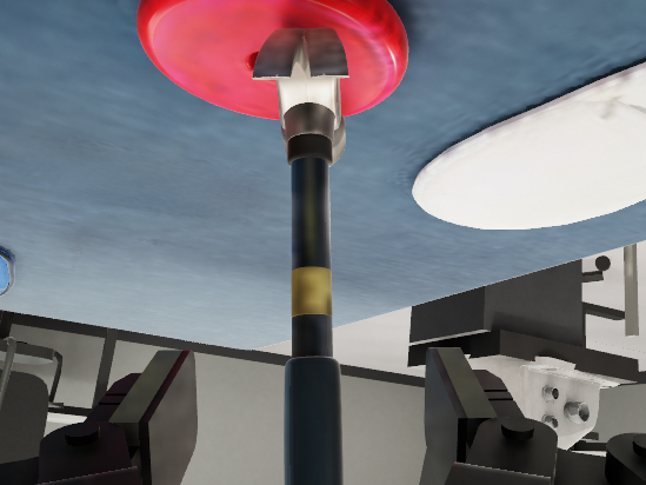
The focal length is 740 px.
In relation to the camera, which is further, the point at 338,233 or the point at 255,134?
the point at 338,233

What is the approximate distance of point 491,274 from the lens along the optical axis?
0.551m

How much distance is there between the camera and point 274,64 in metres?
0.199

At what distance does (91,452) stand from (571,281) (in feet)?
2.584

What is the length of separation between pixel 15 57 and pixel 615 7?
0.773 ft

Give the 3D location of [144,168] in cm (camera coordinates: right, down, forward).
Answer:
(-10.0, -4.1, 41.9)

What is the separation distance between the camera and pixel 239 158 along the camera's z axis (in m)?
0.389

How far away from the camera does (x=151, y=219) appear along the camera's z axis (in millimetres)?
509

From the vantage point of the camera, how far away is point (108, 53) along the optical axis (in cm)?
30.1

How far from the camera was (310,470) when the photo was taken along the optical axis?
20.6cm

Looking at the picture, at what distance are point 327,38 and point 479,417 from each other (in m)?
0.130

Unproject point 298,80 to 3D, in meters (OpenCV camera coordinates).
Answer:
(-0.008, -0.051, 0.231)

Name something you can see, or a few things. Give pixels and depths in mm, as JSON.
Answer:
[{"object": "white shoe insole", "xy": [575, 143], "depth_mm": 302}]

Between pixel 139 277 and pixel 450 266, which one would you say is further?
pixel 139 277

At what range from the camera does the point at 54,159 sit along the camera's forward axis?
1.378ft

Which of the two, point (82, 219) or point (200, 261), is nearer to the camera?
point (82, 219)

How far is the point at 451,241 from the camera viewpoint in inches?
19.12

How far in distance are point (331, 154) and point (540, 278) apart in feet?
2.029
